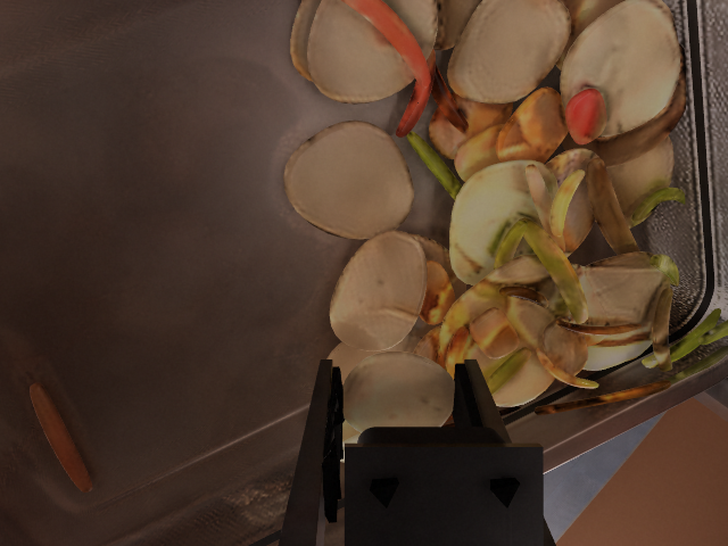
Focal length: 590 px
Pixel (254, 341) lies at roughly 23.2 cm from the camera.
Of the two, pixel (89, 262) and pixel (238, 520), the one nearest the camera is pixel (89, 262).
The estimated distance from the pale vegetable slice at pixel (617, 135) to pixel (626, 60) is 2.8 cm.
